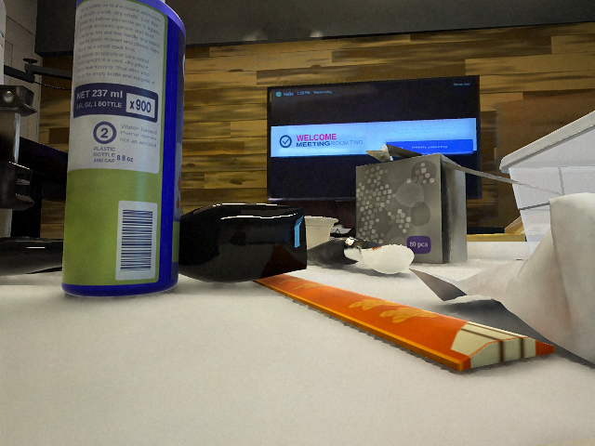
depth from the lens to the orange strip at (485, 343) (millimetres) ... 63
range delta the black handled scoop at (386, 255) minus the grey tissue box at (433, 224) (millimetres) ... -142
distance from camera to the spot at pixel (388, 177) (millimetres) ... 419
